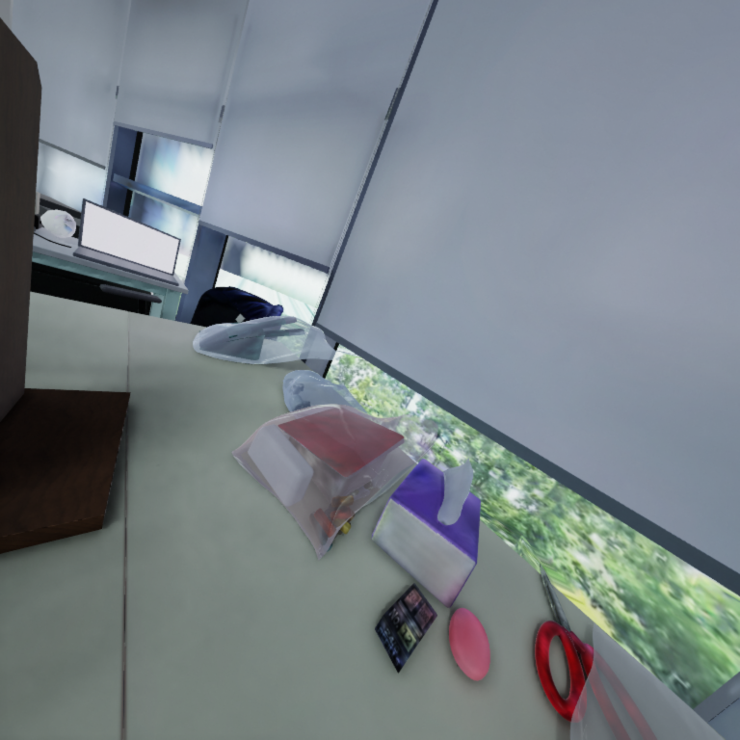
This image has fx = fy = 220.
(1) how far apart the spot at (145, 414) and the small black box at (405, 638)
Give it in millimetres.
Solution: About 371 mm.
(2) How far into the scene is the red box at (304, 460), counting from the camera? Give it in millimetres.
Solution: About 242 mm.
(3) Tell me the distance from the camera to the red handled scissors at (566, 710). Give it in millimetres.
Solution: About 183 mm.
